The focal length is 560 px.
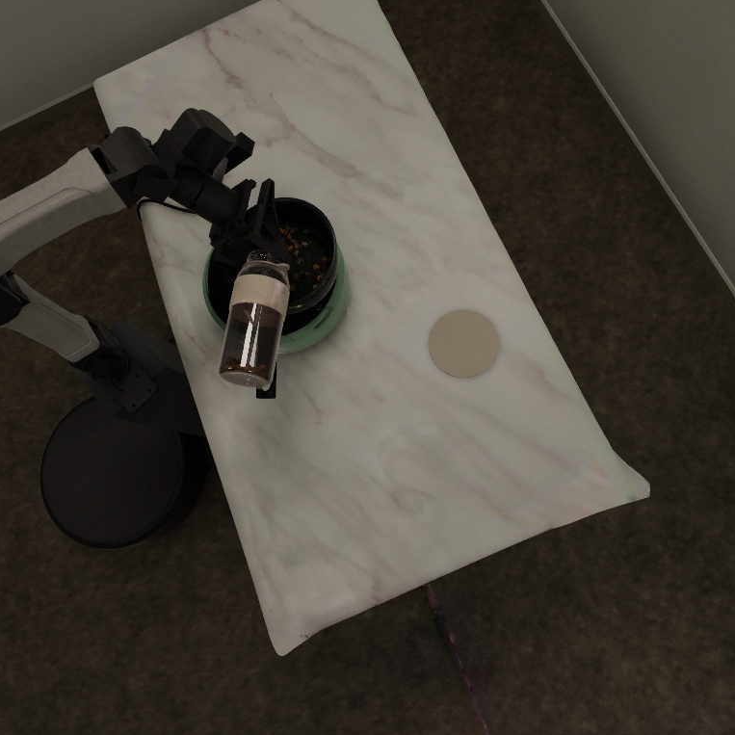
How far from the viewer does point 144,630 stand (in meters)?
1.680

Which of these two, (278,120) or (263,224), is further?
(278,120)

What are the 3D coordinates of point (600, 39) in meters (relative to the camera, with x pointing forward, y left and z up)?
(1.713, -0.712, 1.000)

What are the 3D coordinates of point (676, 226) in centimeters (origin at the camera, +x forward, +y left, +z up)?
(174.1, -96.0, 43.6)

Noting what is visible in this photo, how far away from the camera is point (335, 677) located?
1589 millimetres

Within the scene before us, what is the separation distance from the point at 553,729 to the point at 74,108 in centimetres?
259.1

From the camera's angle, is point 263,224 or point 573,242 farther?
point 573,242

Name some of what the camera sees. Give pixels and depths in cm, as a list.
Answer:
- black saucepan (288,210): 96.9 cm
- clear bottle (250,305): 78.4 cm
- cream round coaster (469,353): 100.3 cm

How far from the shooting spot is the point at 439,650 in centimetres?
157.1

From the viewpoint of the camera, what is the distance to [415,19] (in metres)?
2.011

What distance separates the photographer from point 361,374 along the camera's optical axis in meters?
1.023

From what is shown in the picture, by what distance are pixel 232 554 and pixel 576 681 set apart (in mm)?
1030

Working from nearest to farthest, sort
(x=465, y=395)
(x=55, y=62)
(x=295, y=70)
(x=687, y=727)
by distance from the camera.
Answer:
(x=465, y=395) < (x=295, y=70) < (x=687, y=727) < (x=55, y=62)

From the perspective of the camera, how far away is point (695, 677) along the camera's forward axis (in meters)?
1.483

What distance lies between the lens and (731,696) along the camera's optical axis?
4.804 ft

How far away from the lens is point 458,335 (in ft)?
3.322

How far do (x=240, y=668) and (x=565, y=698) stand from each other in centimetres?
91.1

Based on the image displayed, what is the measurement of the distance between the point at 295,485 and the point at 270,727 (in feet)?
3.314
